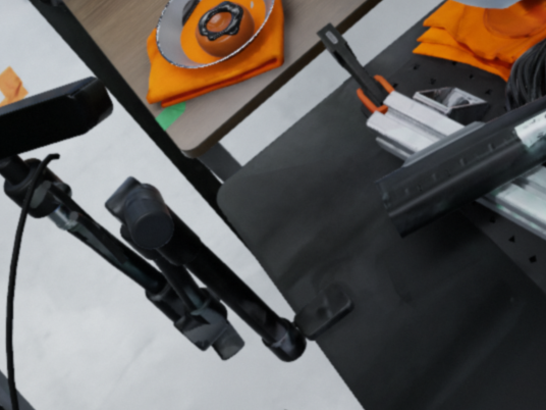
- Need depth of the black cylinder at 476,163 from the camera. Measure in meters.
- 0.85 meters.
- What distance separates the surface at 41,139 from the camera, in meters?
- 0.75 meters.
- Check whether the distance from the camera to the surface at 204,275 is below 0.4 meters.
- No.
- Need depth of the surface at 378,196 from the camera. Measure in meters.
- 0.98 meters.
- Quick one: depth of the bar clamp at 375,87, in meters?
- 1.01 meters.
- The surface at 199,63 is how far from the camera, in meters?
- 1.15 meters.
